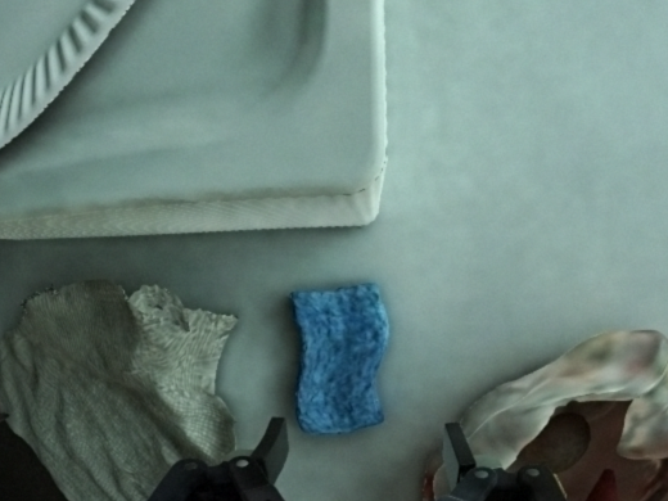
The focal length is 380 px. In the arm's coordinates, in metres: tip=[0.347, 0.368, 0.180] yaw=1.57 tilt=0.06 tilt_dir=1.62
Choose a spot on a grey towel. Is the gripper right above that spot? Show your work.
Grey towel: pixel (150, 395)
Spot straight below the gripper: (364, 367)
Gap right in the picture ~ -0.164 m
Gap up in the picture ~ -0.023 m
Picture right, in the arm's axes = (cos(yaw), sin(yaw)) = (cos(1.57), sin(1.57)) = (0.001, 1.000)
Picture up, in the arm's axes = (-sin(yaw), cos(yaw)) = (-1.000, 0.001)
Move = gap right * picture right + gap up * picture up = -0.164 * (0.001, 1.000) + (-0.023) * (-1.000, 0.001) = (0.023, -0.164) m
New position = tip + move = (0.347, 0.368) + (0.023, -0.164) = (0.370, 0.204) m
Distance to move = sqrt(0.023**2 + (-0.164)**2) = 0.166 m
Lined up (within 0.02 m)? 0.166 >= 0.02, so no
